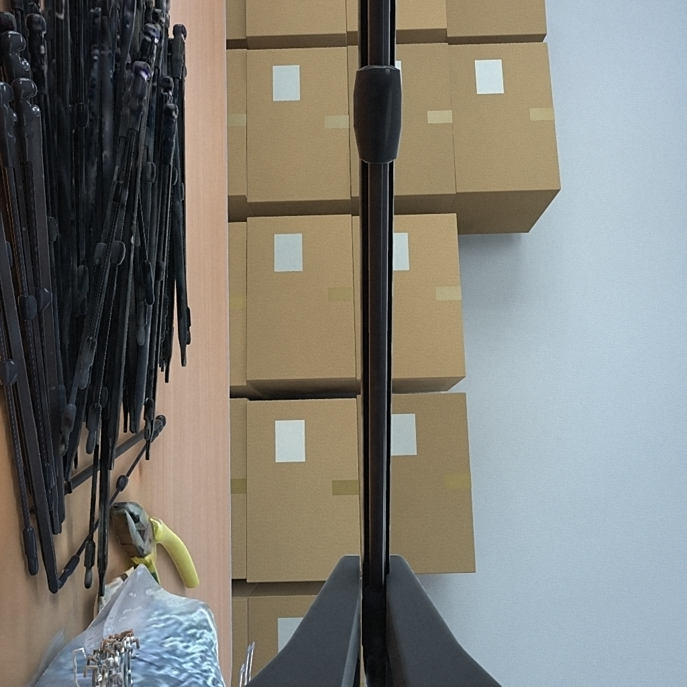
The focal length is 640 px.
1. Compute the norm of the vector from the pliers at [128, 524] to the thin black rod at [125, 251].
Roughly 17.0 centimeters.
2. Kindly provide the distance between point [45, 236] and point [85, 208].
Roughly 3.6 centimeters.
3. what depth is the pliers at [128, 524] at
Roughly 37.5 centimeters.
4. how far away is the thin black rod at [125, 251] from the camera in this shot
Roughly 29.5 centimeters.
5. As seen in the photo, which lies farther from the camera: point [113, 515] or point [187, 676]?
Point [113, 515].
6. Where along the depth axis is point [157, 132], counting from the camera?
Roughly 34.5 centimeters.
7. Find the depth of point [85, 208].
Roughly 30.3 centimeters.
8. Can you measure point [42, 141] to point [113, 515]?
Roughly 21.0 centimeters.
